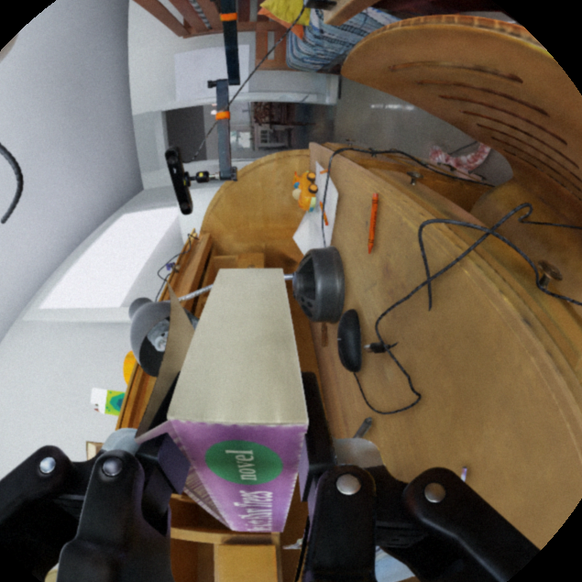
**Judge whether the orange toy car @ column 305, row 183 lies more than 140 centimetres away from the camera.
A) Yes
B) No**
B

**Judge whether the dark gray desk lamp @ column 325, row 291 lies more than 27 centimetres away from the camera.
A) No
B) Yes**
B

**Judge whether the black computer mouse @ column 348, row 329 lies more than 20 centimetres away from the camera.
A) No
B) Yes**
B

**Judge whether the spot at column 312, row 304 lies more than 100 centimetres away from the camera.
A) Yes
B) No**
B

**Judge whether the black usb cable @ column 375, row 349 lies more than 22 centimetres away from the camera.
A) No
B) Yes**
B

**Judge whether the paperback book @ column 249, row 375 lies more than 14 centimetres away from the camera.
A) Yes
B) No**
B

